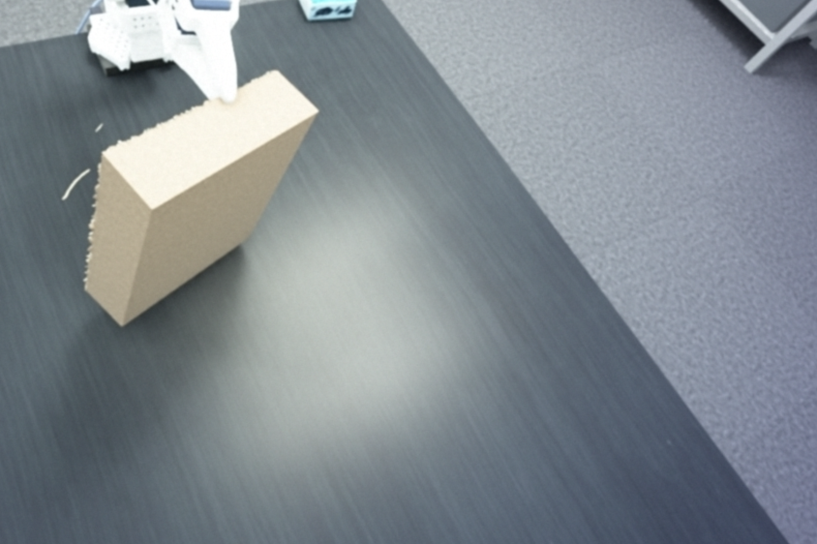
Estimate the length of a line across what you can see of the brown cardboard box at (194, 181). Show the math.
Real size ≈ 22.5 cm
Edge pixels: (88, 256), (309, 101)
Size in pixels = √((309 − 88)² + (256 − 101)²) = 270 px
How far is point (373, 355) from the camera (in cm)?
65.2
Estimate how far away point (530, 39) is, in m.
1.738
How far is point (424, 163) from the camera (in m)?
0.808
